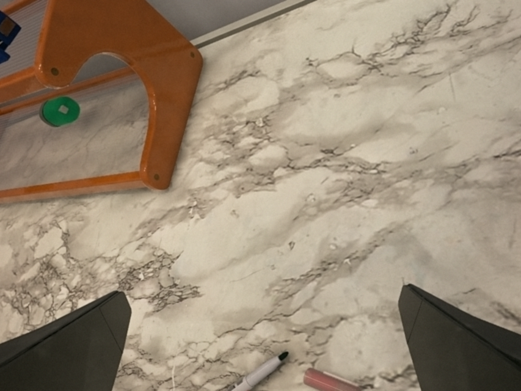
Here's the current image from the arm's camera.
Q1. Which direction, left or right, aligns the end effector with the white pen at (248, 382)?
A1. Left

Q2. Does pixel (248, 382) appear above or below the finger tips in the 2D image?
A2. Below

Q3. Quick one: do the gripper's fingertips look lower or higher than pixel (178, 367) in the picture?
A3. Higher

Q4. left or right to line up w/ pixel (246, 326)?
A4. Left

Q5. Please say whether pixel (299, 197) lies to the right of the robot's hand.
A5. Yes

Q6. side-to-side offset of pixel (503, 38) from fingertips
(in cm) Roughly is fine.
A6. Right 18 cm

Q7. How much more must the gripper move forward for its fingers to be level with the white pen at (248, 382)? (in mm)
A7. Around 72 mm

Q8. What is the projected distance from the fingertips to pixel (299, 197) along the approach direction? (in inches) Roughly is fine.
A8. Around 8 in

